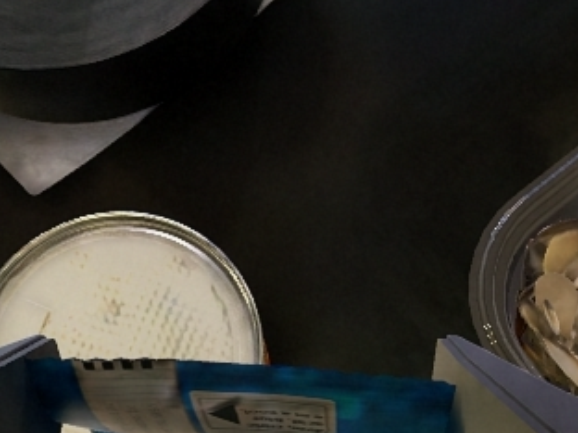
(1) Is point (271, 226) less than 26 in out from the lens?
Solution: yes
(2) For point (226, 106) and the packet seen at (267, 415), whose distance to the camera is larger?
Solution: Probably point (226, 106).
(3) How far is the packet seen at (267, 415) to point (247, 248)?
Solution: Looks like 9.4 in.
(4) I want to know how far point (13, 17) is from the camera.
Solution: It's roughly 13.2 in from the lens.
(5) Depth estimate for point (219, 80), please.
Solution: Point (219, 80) sits about 14.9 in away.
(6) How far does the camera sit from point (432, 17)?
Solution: Roughly 15.1 in.
